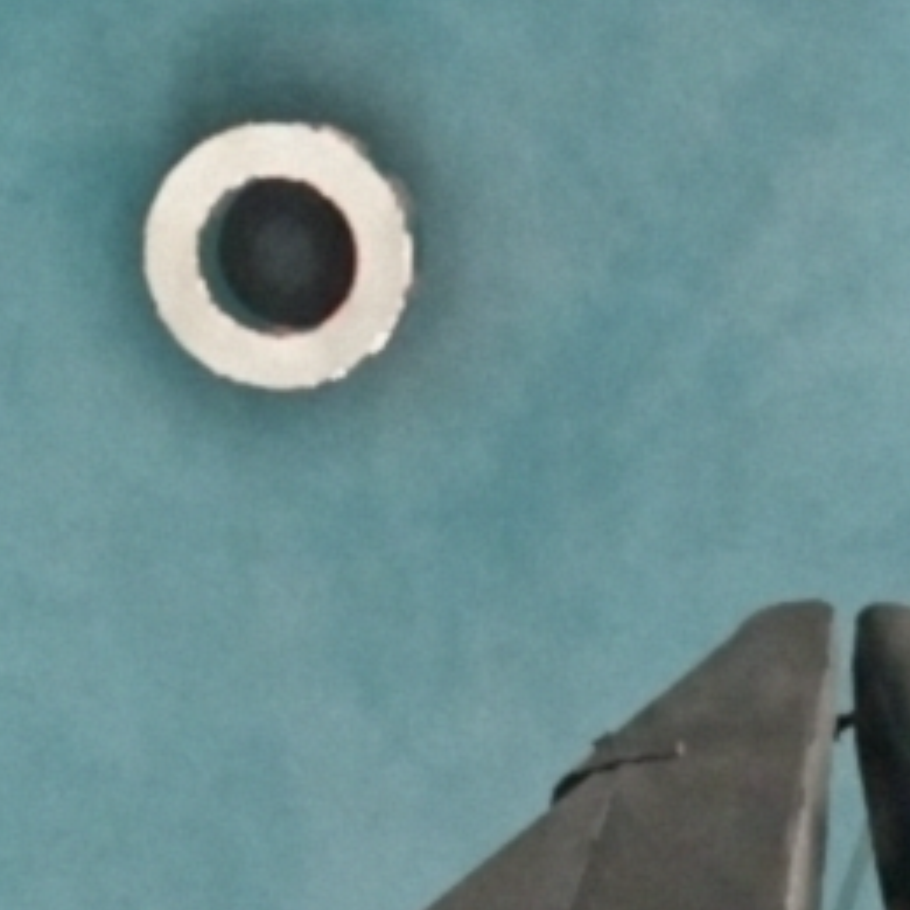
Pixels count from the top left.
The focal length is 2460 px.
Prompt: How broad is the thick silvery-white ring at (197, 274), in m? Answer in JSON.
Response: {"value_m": 0.026}

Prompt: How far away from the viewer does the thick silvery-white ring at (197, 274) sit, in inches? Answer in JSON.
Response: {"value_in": 9.1}

